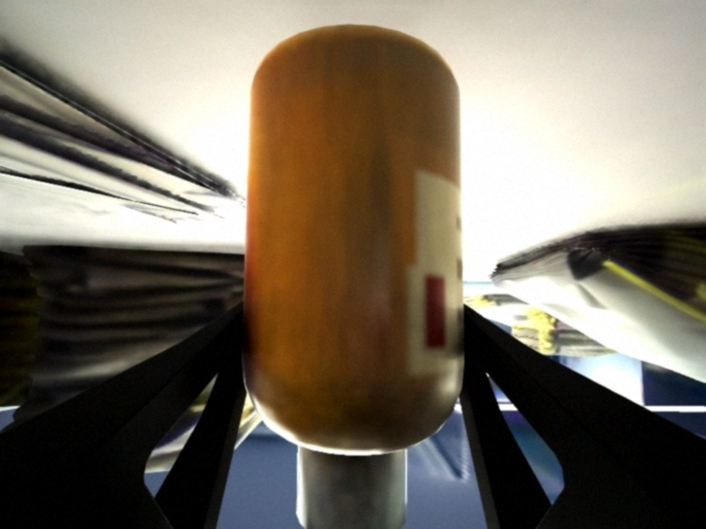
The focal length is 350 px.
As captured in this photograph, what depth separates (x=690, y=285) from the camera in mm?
437

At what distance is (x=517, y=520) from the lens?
0.084 metres

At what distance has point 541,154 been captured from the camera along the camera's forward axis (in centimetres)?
25.4

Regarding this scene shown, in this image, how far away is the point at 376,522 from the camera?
92 mm

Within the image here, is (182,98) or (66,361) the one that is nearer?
(182,98)

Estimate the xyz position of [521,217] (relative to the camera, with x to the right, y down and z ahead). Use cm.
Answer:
(20.0, -5.6, 42.0)

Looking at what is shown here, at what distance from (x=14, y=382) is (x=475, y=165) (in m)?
1.033

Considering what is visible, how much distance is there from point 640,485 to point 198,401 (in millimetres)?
829

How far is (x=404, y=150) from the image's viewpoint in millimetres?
83

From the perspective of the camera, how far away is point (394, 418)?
8.0 centimetres

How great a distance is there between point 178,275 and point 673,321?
82.2 centimetres

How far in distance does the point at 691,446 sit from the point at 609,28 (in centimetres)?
16.0

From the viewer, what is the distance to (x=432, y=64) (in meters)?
0.089

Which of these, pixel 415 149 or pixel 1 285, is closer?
pixel 415 149

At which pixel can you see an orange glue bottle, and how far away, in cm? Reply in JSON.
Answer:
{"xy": [385, 146], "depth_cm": 8.2}

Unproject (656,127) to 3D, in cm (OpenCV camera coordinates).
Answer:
(18.4, -8.3, 21.5)

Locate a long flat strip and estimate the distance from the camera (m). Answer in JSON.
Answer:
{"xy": [89, 177], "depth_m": 0.235}

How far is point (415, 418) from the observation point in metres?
0.082

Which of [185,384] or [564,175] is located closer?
[185,384]
